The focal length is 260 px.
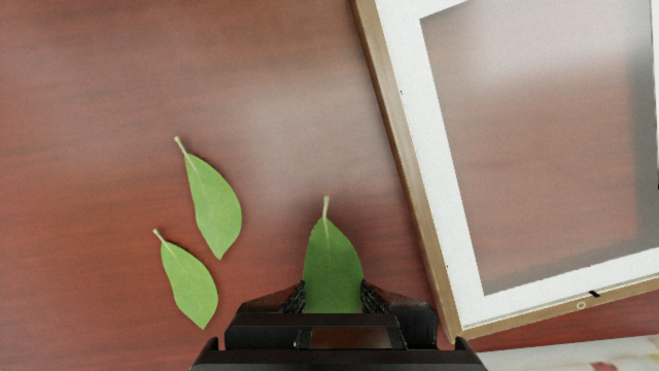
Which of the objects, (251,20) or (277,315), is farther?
(251,20)

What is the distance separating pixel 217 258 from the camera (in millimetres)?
239

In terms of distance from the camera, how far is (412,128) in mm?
196

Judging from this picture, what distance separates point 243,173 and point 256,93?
69mm

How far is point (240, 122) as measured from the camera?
0.216 meters

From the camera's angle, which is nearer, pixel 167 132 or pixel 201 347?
pixel 167 132

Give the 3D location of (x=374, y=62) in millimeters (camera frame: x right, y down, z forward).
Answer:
(32, -88, 183)

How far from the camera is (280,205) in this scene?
9.16 inches

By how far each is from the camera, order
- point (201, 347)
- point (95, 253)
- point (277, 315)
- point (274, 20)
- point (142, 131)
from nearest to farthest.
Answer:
1. point (277, 315)
2. point (274, 20)
3. point (142, 131)
4. point (95, 253)
5. point (201, 347)

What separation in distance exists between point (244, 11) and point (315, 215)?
0.570 feet

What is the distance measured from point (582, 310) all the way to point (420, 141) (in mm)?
249

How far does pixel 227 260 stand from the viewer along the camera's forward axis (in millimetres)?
246

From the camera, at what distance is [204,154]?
222 mm

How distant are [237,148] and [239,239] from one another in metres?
0.085

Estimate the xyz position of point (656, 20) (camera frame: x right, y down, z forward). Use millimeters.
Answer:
(227, -115, 178)

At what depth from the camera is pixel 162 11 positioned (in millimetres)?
197

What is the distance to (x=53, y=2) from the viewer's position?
19.6 centimetres
